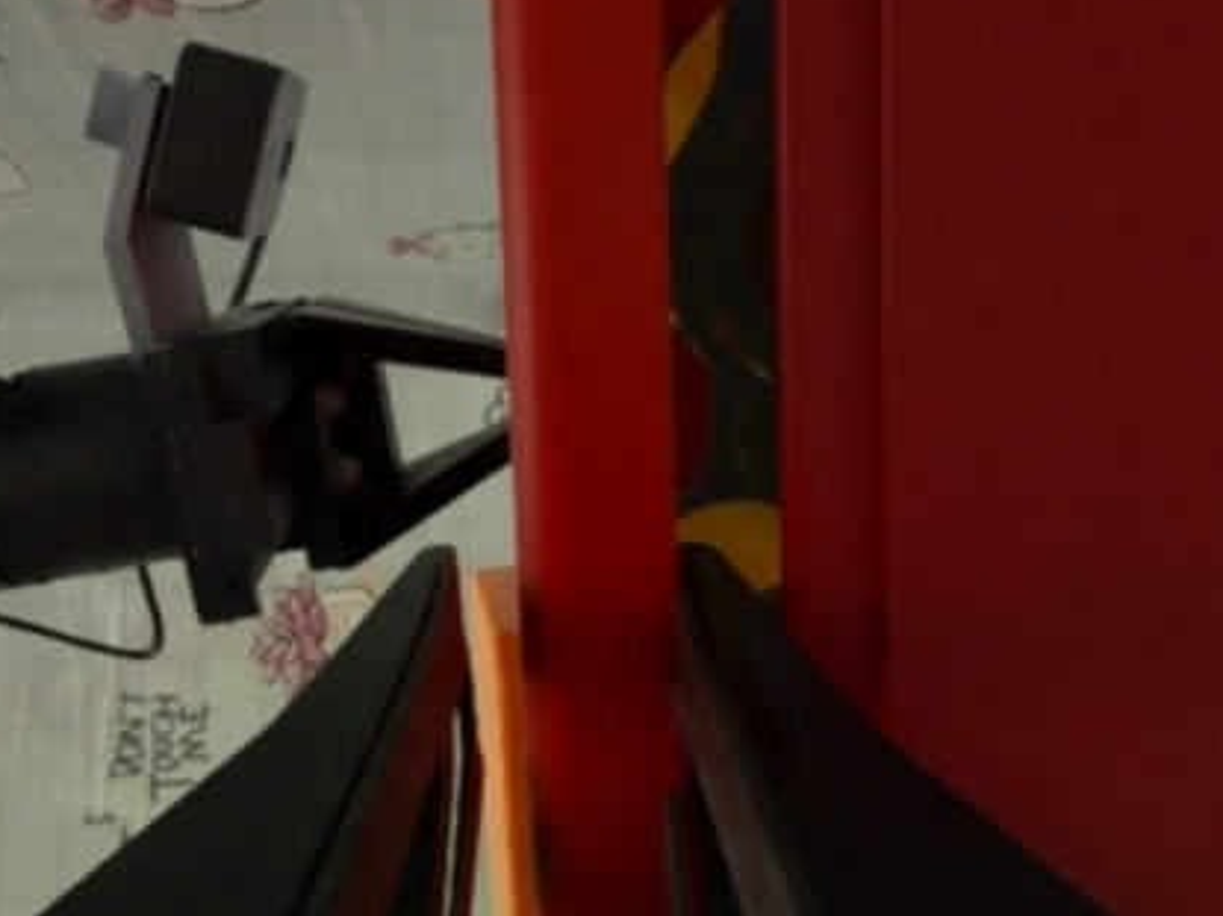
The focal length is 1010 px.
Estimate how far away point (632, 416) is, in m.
0.083
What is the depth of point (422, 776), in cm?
7.1
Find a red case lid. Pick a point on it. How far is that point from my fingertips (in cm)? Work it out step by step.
Where the fingertips would meet: at (559, 602), depth ≈ 9.9 cm
Red case lid: at (620, 446), depth ≈ 8.3 cm
Ahead = object depth - fingertip depth = 8.3 - 9.9 = -1.6 cm
Right of the fingertips ≈ 0.5 cm
Down from the fingertips ≈ -1.7 cm
Straight-line distance = √(ahead² + right² + down²) = √((-1.6)² + 0.5² + (-1.7)²) = 2.4 cm
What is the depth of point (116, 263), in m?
0.235
